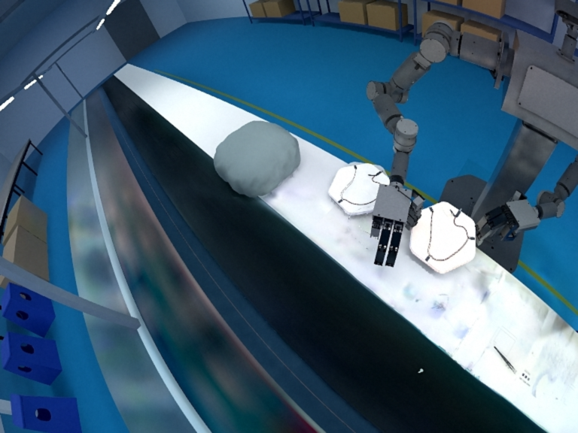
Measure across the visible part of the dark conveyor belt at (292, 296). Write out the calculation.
Real size ~ 29.5 cm
Edge pixels: (270, 325), (328, 254)
Size in pixels = sqrt((328 - 270)**2 + (325 - 254)**2) = 92 px
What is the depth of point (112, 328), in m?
0.868
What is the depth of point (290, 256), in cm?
86.4
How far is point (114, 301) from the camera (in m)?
0.940
